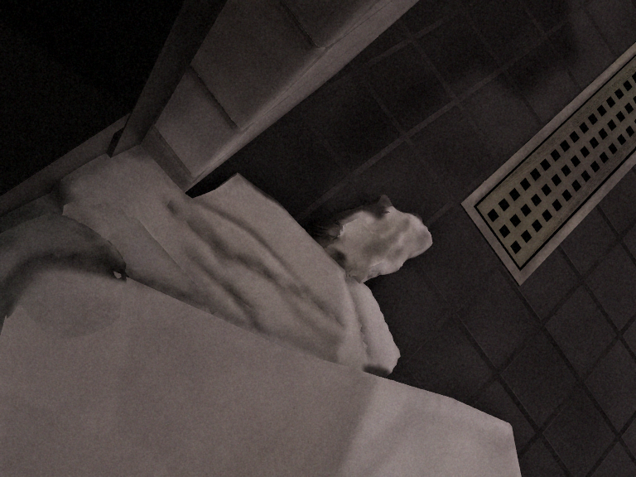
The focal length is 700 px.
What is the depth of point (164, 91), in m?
0.26
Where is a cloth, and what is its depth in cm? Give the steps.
Location: (66, 262)
Opposite edges: (64, 215), (64, 338)
Apparent size = 338 − 215 = 123 px
Physical size ≈ 5.7 cm
Depth = focal length × physical size ÷ apparent size = 700 × 5.7 ÷ 123 = 32.4 cm
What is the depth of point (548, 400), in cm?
47.5
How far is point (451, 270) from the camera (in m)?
0.46
